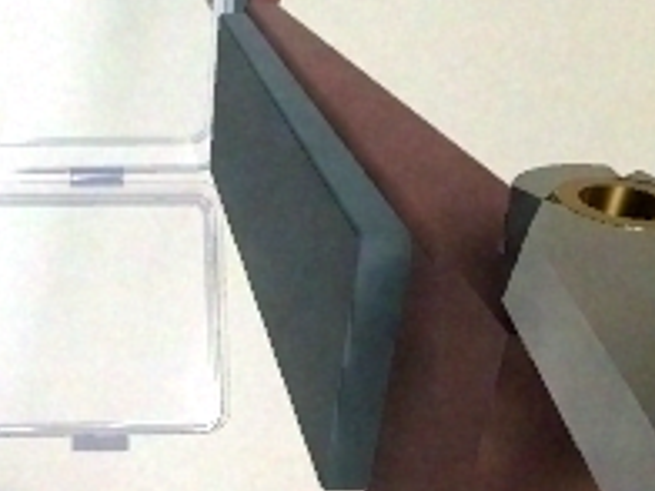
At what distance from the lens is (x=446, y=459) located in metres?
0.050

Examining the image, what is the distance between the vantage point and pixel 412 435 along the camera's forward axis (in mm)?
55

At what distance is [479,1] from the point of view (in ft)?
0.895

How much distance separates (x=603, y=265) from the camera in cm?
4.0
